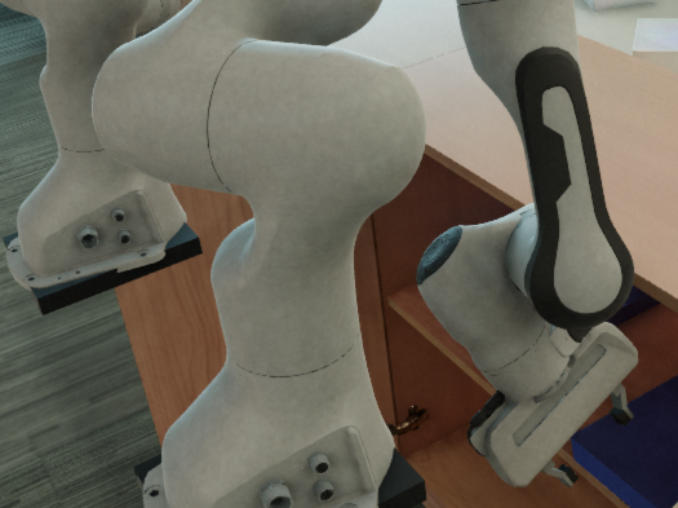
From the camera, how far is the point at (510, 248)?
=> 99cm
From the camera, how far is the point at (235, 339)?
=> 77cm
From the camera, how far is the point at (386, 256)?
=> 178cm
From the camera, how far is the point at (629, 210)?
=> 120cm
